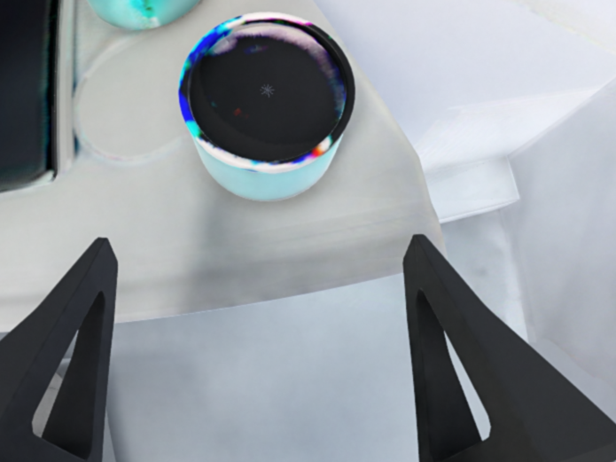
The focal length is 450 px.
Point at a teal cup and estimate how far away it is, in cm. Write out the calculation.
Location: (301, 97)
Edge pixels: (234, 17), (309, 187)
Size in pixels = √((309 - 234)² + (187 - 17)²) = 186 px
Physical size ≈ 7.2 cm
Distance from the camera = focal length · physical size / size in pixels = 450 · 7.2 / 186 = 17.4 cm
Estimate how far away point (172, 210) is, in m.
0.195
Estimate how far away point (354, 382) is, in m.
0.978
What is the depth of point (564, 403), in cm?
6.1
